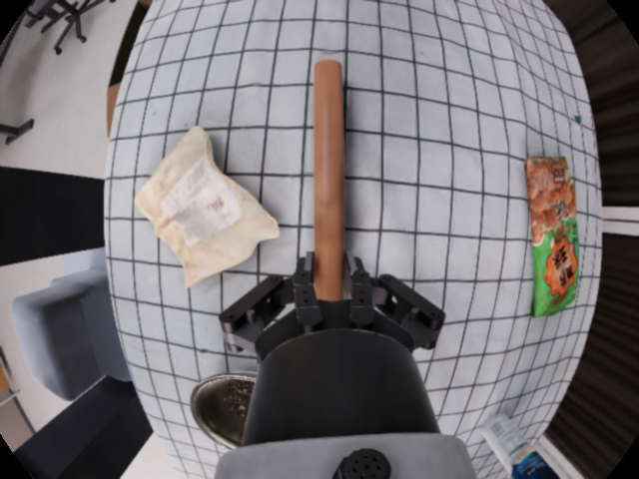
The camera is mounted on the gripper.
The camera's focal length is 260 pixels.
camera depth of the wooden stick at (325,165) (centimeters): 19.8
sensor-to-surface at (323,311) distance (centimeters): 14.3
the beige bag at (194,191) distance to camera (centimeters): 20.4
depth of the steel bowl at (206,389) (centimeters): 21.8
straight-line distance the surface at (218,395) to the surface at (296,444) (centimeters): 26.1
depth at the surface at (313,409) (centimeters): 6.1
